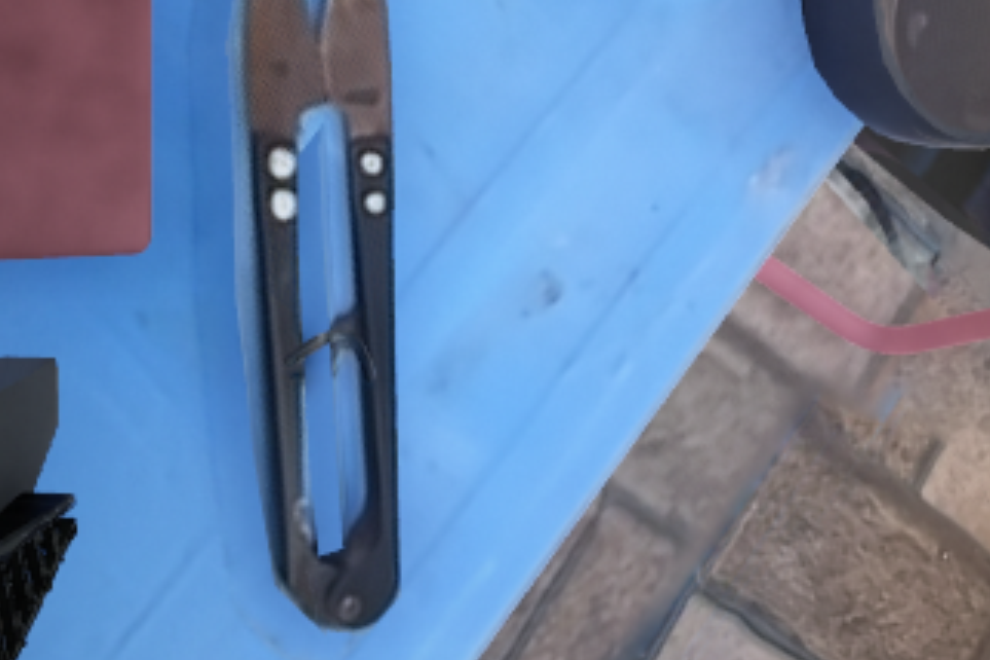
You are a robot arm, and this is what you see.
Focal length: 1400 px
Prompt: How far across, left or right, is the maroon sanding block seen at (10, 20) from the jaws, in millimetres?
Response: 24mm left or so.

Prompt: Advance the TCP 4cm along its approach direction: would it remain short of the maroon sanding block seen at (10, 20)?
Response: No.

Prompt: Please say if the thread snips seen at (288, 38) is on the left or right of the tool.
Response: Confirmed: right.

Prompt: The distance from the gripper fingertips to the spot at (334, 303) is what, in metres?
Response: Estimated at 0.076m.

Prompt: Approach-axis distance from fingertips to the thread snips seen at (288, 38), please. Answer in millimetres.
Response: 56mm forward.

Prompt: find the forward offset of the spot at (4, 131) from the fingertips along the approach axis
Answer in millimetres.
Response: 21mm ahead.

